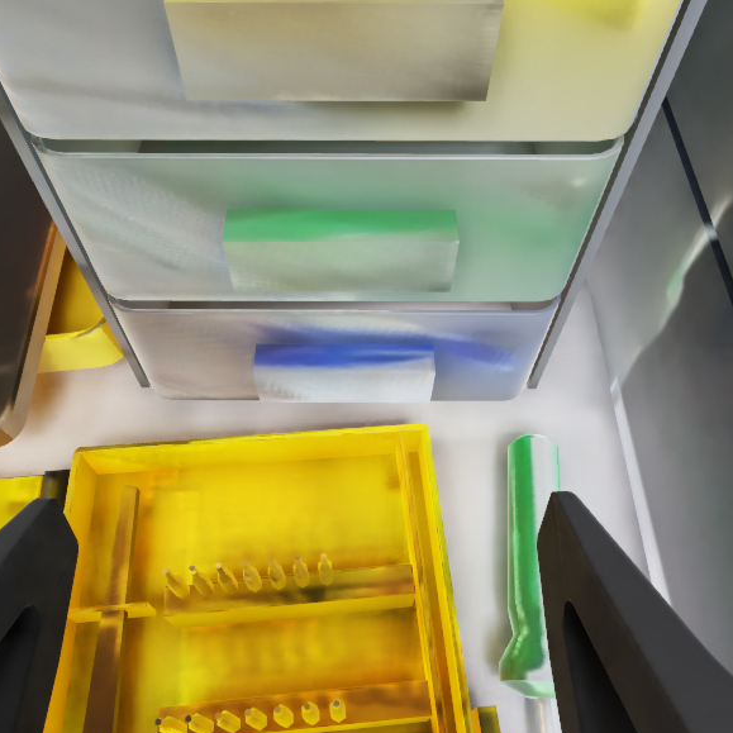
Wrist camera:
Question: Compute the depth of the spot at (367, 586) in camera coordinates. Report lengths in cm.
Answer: The camera is 18.5 centimetres from the spot at (367, 586).

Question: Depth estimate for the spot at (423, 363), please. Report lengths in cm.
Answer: Roughly 19.9 centimetres from the viewpoint.

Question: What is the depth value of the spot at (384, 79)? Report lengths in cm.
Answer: It's roughly 11.6 centimetres from the lens.

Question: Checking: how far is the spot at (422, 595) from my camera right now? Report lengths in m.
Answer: Looks like 0.184 metres.

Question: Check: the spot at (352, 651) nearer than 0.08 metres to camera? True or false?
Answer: false

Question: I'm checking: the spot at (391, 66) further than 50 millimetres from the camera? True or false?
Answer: true

